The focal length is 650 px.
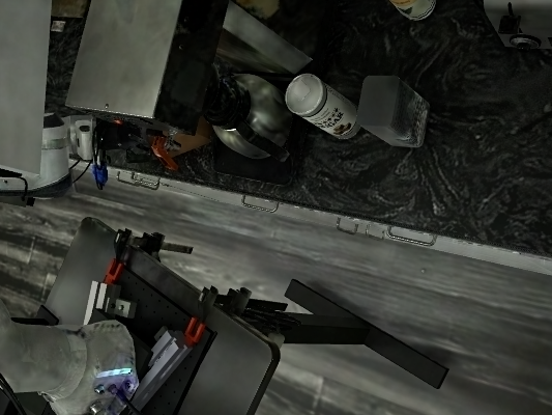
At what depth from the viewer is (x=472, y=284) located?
6.594 ft

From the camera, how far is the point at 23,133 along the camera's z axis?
1.099 meters

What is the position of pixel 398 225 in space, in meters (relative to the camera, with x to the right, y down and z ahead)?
(0.234, 0.035, 1.246)

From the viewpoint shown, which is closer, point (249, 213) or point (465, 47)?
point (465, 47)

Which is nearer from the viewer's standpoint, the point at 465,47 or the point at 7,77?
the point at 7,77

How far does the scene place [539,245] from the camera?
109.8cm

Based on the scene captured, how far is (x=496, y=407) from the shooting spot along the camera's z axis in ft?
6.271

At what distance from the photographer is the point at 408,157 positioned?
49.28 inches

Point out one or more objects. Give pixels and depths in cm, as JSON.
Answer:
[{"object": "steel coffee pot", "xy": [251, 131], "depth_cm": 125.1}]

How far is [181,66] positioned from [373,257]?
4.316 feet

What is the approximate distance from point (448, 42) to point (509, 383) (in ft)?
3.659

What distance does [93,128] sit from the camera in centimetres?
146.4

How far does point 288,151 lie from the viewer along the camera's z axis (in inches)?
53.04

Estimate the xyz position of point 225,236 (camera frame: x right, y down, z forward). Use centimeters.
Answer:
(-20.0, 11.2, 255.1)

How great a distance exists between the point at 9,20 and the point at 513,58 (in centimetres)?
89.0

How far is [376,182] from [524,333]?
0.922m

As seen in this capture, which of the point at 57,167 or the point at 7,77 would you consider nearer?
the point at 7,77

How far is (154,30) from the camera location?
40.88 inches
